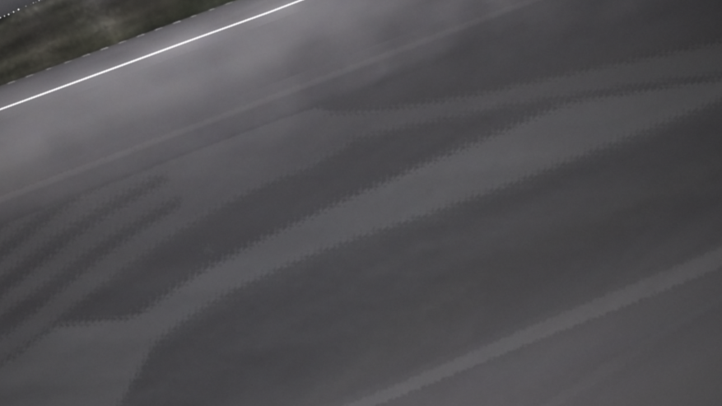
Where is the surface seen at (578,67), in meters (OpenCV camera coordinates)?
(0.025, -0.016, 0.374)

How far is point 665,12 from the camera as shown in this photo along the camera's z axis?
1.227 ft

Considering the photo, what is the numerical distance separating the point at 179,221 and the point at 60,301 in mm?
16

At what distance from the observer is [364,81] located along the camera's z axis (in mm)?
358

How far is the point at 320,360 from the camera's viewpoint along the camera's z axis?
1.287 feet

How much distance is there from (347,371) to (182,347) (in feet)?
0.089

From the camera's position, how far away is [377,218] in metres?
0.377

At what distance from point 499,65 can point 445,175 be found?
0.017 meters

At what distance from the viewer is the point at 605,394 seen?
1.367 feet

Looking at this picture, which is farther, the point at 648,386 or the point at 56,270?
the point at 648,386

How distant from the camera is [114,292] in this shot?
36.4 cm

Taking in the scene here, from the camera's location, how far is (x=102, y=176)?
34.9 cm

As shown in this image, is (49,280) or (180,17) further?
(180,17)

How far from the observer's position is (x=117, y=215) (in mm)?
355

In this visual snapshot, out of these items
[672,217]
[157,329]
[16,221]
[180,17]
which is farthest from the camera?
[180,17]

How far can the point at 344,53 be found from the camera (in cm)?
35.6

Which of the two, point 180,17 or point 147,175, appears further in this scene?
point 180,17

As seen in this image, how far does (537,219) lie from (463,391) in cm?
2.8

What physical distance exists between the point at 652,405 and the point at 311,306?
0.059m

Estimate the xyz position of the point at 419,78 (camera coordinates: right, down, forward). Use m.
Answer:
(0.007, -0.014, 0.362)

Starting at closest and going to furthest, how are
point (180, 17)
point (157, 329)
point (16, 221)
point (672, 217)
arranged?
point (16, 221) → point (157, 329) → point (672, 217) → point (180, 17)

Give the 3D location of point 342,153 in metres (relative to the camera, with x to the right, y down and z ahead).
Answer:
(-0.002, -0.006, 0.365)
